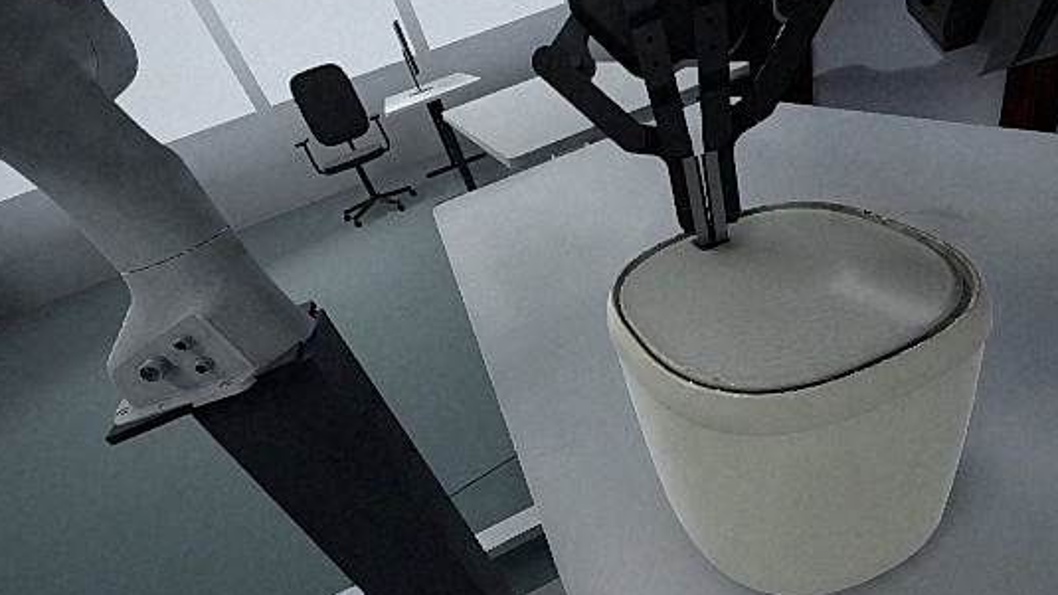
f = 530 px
[request] What does the cream trash bin measure across? Reply in plain English.
[reply] The cream trash bin: about 12.3 cm.
[request] If I'm looking through this camera, how far away is the cream trash bin? Reply in plain English.
[reply] Roughly 16.8 cm.
